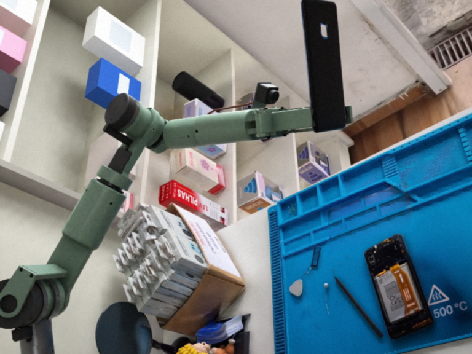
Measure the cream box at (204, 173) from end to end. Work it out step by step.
True span ~ 17.7 cm
Edges: (174, 156), (224, 184)
Apparent span = sqrt((224 - 174)**2 + (184 - 156)**2) = 57 px
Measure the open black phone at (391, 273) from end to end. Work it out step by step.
True span ~ 16.1 cm
Edges: (380, 242), (413, 332)
Apparent span = sqrt((413 - 380)**2 + (332 - 242)**2) = 96 px
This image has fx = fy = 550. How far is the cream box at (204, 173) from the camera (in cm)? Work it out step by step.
Depth = focal length * true span / apparent span = 550 * 17.7 / 57 = 170.8 cm
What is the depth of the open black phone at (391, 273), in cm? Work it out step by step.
Depth = focal length * true span / apparent span = 550 * 16.1 / 96 = 92.2 cm
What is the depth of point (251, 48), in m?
2.086
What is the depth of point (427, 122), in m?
2.264
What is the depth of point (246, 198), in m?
1.873
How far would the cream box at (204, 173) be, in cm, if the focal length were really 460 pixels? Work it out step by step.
Depth = focal length * true span / apparent span = 460 * 17.7 / 57 = 142.8 cm
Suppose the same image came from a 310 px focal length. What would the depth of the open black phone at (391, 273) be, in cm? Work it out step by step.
Depth = focal length * true span / apparent span = 310 * 16.1 / 96 = 52.0 cm
